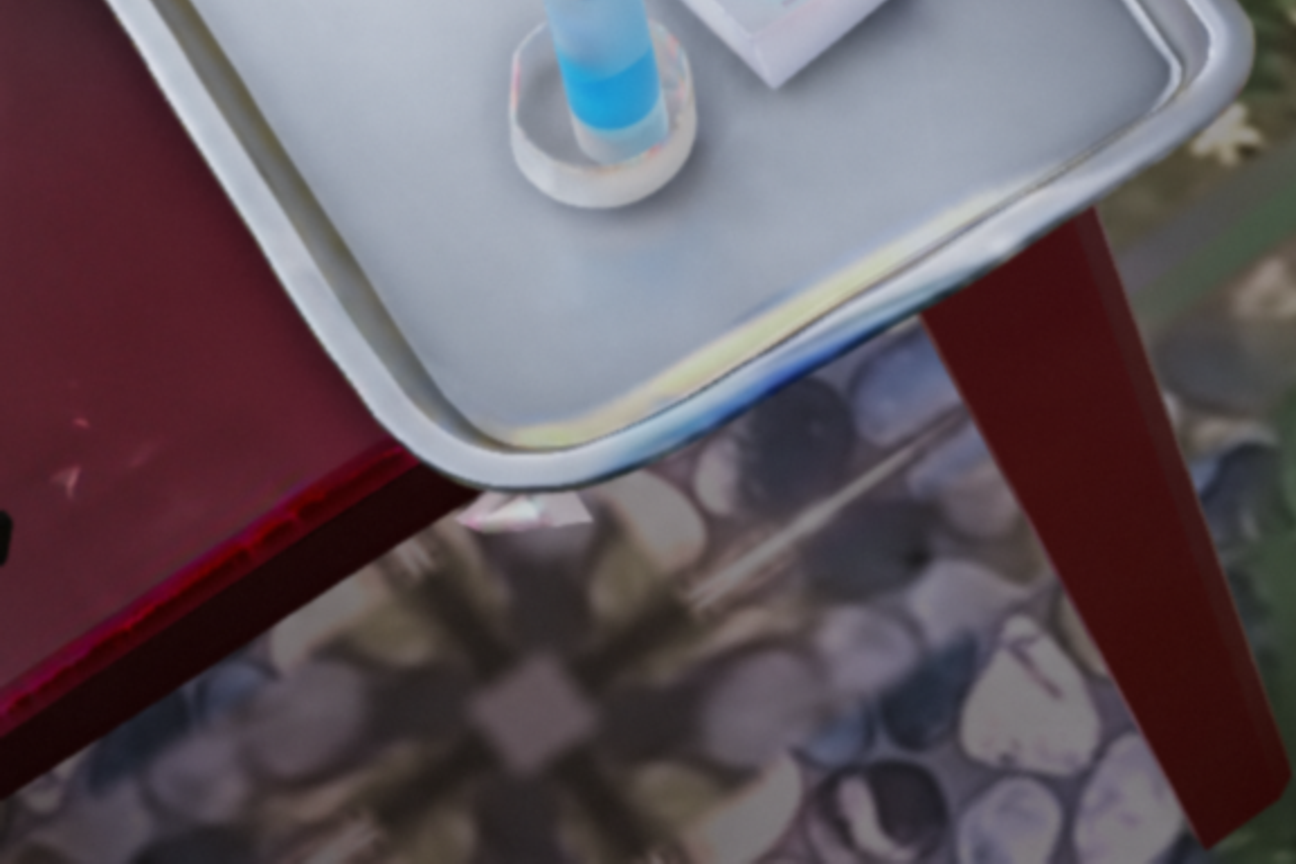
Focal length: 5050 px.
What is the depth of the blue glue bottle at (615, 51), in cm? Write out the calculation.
True size ≈ 2.1 cm
Edges: (560, 65), (652, 43)
Apparent size = √((652 − 560)² + (65 − 43)²) = 95 px
Depth = focal length × true size / apparent size = 5050 × 2.1 / 95 = 111.6 cm
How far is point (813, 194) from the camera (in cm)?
116.6
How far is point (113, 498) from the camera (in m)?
1.143
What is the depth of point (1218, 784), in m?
1.592
